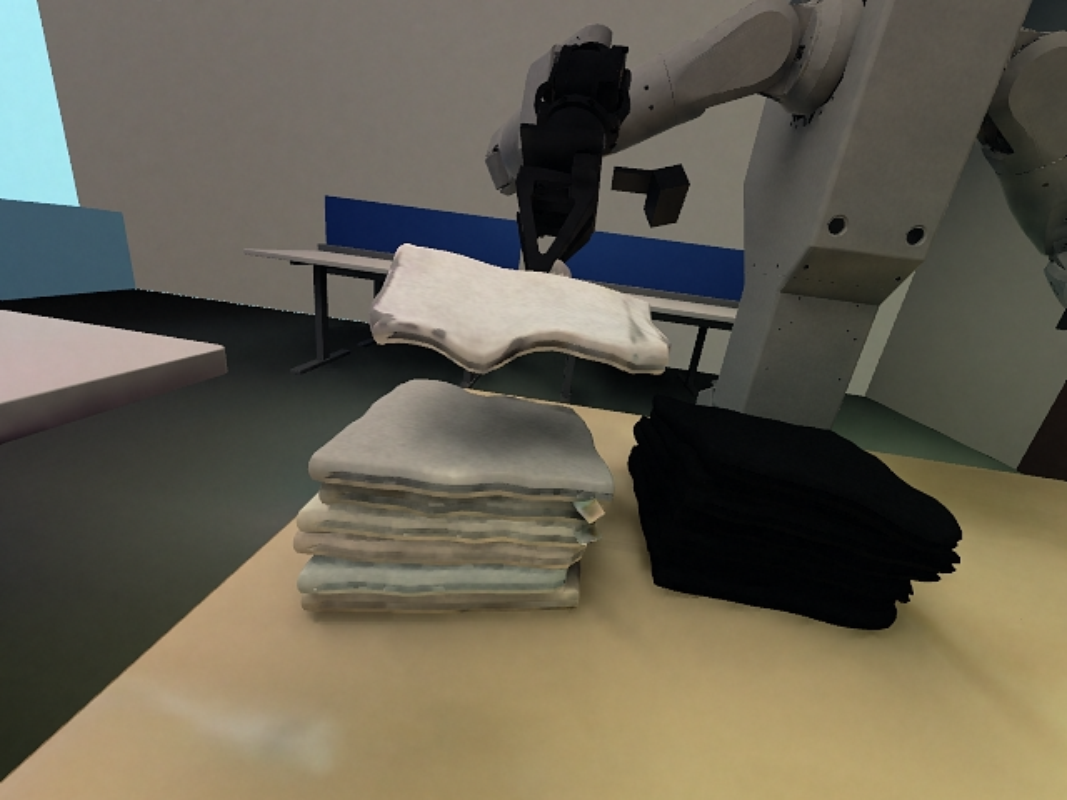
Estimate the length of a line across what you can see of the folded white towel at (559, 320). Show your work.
Actual size ≈ 15.7 cm
Opposite edges: (373, 300), (661, 332)
Size in the image = √((661 − 373)² + (332 − 300)²) = 290 px
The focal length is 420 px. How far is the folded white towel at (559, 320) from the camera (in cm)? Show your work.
Depth = focal length × actual size / size in the image = 420 × 15.7 / 290 = 22.7 cm
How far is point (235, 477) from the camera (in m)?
1.59
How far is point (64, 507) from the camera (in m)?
1.33
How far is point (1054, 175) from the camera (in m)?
0.72
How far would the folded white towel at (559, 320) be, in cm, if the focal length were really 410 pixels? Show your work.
Depth = focal length × actual size / size in the image = 410 × 15.7 / 290 = 22.2 cm
